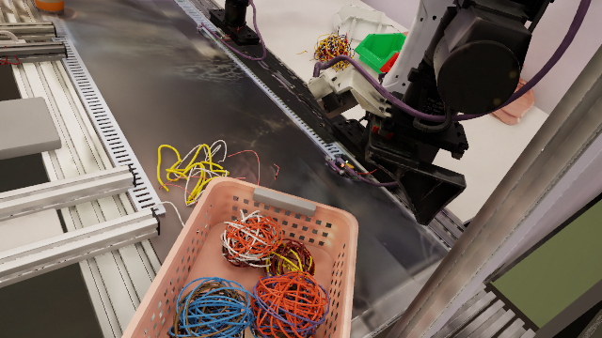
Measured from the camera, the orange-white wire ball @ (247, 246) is 0.50 meters away.
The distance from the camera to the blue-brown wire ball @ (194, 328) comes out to 0.41 meters.
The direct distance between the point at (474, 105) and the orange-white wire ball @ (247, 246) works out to 0.32 meters.
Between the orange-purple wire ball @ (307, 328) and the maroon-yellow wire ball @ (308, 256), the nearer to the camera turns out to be the orange-purple wire ball.
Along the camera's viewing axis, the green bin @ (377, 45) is 1.22 meters out.
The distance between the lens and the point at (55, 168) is 0.62 meters.
